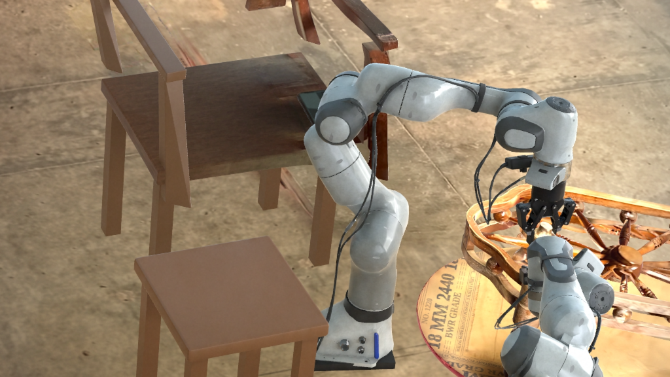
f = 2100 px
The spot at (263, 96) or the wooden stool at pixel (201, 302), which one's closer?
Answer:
the wooden stool at pixel (201, 302)
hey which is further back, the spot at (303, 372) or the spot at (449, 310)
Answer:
the spot at (449, 310)
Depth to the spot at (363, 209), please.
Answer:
16.0ft
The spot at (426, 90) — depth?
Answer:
15.2ft
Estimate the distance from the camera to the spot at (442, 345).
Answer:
16.6ft
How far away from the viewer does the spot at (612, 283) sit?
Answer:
17.6ft
